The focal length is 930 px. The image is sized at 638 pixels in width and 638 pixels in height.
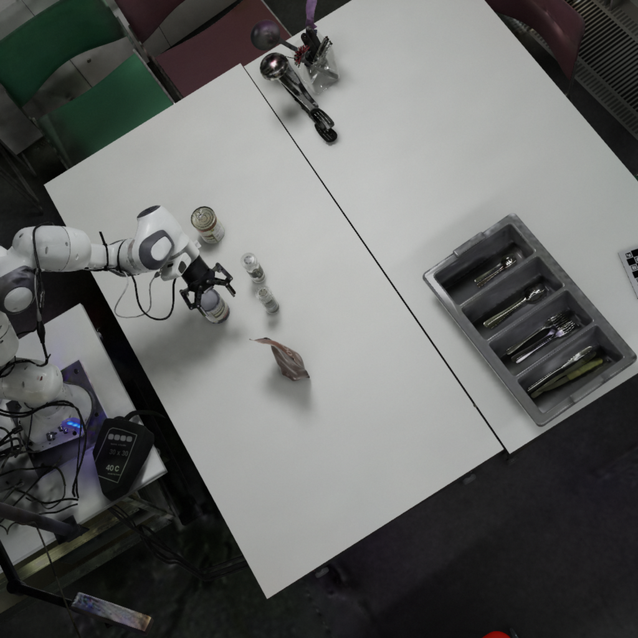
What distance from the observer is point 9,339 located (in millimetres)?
2240

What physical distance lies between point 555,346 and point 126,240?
3.907ft

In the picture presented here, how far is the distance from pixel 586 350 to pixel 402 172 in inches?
30.07

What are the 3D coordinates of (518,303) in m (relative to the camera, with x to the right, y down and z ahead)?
(0.556, -0.043, 2.596)

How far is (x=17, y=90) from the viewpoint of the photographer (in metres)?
3.34

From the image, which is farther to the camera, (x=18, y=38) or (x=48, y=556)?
(x=18, y=38)

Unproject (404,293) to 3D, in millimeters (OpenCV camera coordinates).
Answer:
(247, -73, 2680)

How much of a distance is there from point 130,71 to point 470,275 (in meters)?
1.59

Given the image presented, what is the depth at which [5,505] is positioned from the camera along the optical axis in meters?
2.24

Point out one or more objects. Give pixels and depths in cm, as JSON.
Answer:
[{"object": "black case", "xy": [125, 461], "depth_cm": 257.3}, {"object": "brown pouch", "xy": [288, 364], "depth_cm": 255.9}, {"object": "utensil", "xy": [590, 364], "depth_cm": 250.8}, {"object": "grey cutlery tray", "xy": [483, 251], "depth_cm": 263.7}]

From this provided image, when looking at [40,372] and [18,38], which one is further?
[18,38]

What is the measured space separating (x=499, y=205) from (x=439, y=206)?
17.5cm

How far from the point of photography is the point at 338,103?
291.7 cm

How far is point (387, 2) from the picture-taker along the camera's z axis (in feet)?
9.85

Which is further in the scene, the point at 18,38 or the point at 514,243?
the point at 18,38

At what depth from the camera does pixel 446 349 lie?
8.550ft

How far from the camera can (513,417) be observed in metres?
2.51

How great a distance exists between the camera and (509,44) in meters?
2.88
